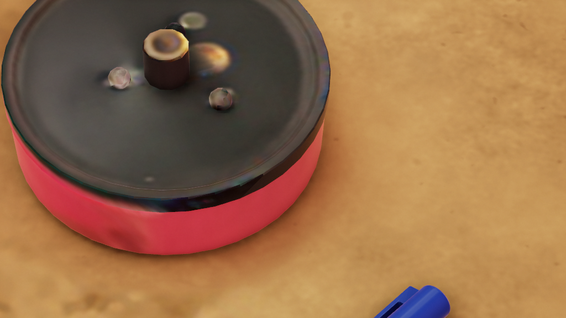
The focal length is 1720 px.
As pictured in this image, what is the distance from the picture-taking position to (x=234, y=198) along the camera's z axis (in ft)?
1.410

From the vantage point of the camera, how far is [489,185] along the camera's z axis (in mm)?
462

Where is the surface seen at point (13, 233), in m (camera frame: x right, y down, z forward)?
(-0.071, 0.019, 0.450)

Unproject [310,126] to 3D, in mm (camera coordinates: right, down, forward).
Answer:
(7, -8, 440)

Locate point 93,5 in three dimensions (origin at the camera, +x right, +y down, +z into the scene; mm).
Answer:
(-51, -42, 464)

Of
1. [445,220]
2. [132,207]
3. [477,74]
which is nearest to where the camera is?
[132,207]

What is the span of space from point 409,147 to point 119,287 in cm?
9.0

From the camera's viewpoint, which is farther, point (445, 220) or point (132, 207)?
point (445, 220)

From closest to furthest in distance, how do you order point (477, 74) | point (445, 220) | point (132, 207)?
1. point (132, 207)
2. point (445, 220)
3. point (477, 74)

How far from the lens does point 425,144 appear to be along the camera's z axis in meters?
0.471

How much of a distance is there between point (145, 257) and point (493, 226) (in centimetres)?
9.2

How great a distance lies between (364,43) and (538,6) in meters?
0.054

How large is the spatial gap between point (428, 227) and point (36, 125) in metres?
0.106

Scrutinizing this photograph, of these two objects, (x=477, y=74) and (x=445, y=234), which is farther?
(x=477, y=74)

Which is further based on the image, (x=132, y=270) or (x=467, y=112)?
(x=467, y=112)

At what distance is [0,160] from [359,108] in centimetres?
10.0

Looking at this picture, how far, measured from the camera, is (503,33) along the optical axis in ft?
1.637

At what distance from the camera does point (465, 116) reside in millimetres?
478

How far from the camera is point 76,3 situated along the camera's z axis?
0.465 m

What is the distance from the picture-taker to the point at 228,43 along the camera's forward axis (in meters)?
0.457

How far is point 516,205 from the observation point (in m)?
0.458

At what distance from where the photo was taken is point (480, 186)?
46.2cm
